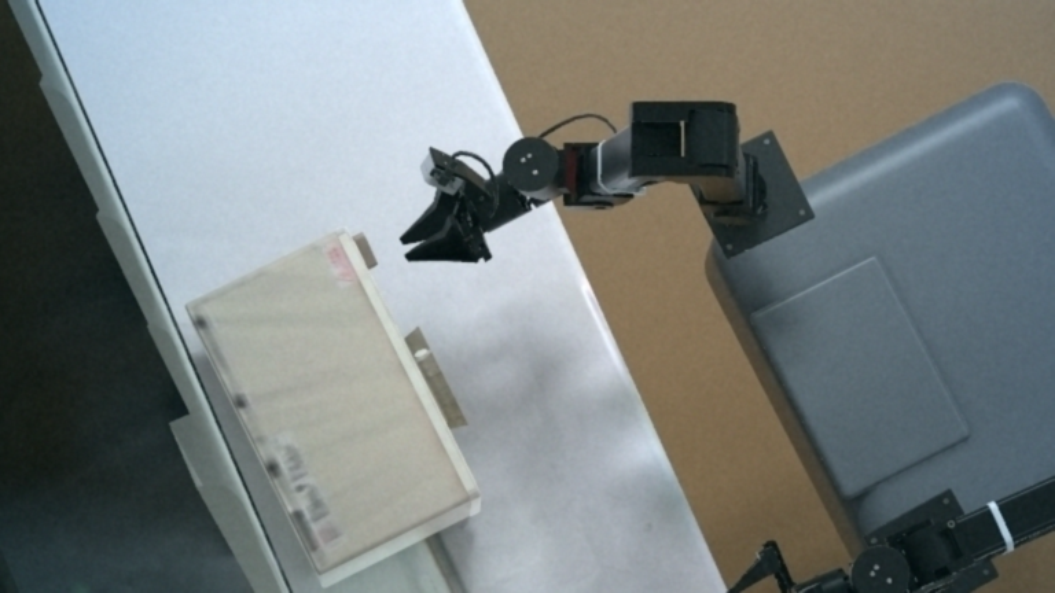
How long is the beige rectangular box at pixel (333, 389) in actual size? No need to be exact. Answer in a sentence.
The length of the beige rectangular box at pixel (333, 389) is about 0.4 metres.

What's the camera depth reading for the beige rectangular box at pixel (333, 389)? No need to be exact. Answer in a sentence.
The estimated depth of the beige rectangular box at pixel (333, 389) from the camera is 4.3 metres.

